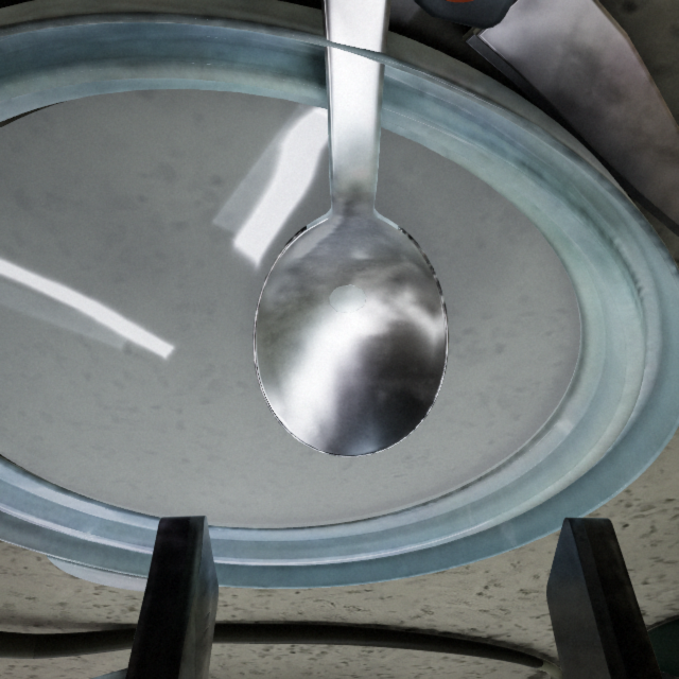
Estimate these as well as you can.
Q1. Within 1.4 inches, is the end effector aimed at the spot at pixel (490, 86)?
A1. no

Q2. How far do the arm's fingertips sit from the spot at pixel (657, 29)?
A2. around 4 inches

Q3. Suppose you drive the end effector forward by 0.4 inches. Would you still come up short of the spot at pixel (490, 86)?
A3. yes

